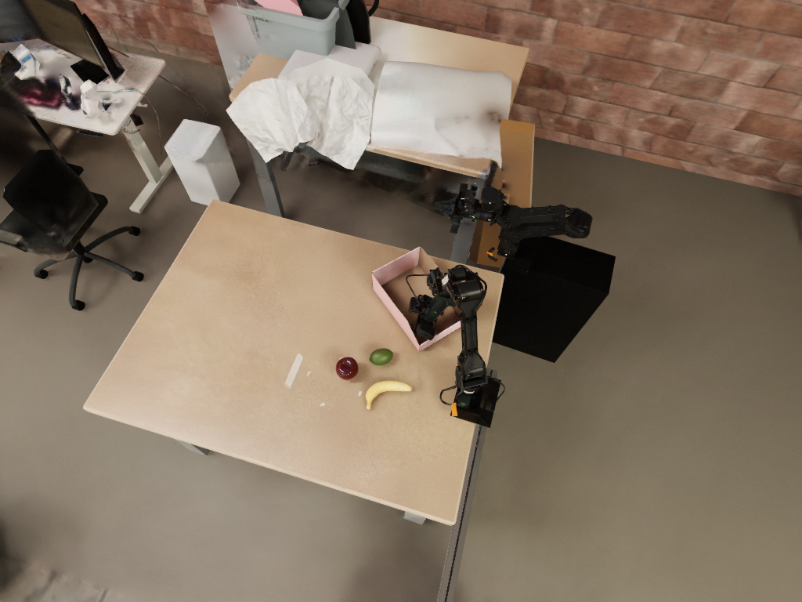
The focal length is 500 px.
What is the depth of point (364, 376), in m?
1.703
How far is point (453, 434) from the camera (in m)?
1.618
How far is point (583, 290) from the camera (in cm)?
196.6
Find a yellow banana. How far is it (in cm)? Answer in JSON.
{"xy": [400, 385], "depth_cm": 165.8}
